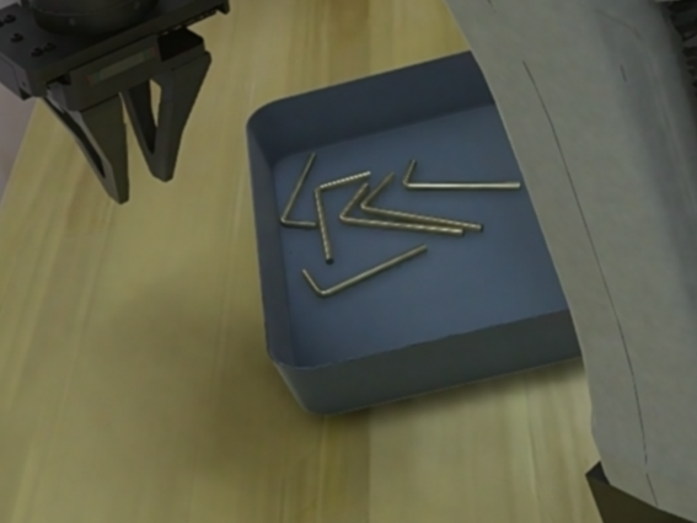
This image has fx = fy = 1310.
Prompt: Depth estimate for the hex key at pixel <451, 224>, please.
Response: 79 cm

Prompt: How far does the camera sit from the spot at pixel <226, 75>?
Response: 100 cm

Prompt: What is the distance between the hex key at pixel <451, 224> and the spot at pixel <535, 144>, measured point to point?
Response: 42 cm

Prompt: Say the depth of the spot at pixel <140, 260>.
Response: 84 cm

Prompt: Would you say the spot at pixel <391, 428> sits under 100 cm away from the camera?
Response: yes

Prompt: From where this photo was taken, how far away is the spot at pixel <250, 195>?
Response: 87 cm

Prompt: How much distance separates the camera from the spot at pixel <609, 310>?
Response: 39 cm

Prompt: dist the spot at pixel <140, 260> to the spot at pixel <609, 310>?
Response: 50 cm

